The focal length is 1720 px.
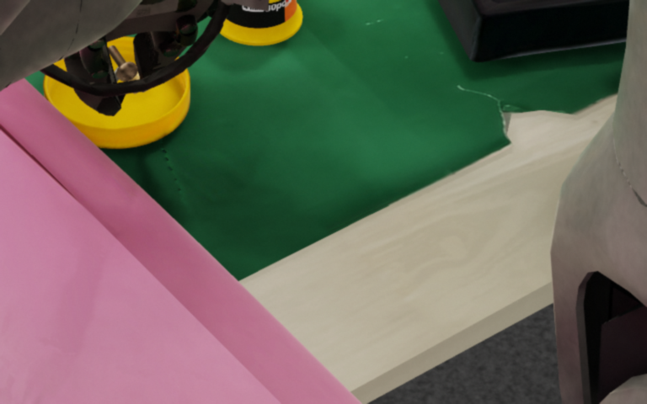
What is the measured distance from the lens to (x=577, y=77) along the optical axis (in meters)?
0.959

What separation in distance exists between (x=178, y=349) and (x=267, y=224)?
0.704ft

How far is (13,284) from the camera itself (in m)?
0.680

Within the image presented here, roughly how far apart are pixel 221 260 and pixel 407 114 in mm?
149

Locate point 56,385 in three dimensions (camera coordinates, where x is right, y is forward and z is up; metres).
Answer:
(-0.101, 0.653, -0.070)

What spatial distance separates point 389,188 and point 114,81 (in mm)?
151

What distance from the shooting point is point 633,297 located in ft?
2.320

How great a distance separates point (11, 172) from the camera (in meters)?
0.723

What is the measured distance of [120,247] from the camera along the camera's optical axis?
2.298ft

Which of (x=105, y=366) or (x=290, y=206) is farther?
(x=290, y=206)

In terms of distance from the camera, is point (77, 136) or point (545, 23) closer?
point (77, 136)

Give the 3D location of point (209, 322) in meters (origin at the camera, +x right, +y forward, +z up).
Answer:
(-0.045, 0.679, -0.048)

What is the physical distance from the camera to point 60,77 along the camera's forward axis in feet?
2.503

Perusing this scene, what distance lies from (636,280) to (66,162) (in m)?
0.258

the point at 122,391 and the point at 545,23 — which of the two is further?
the point at 545,23

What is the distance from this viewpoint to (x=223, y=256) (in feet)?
2.778

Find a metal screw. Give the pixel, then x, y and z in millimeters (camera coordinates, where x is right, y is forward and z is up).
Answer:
[125,72], at (-103, 891, 67)

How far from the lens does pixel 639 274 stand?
627 millimetres
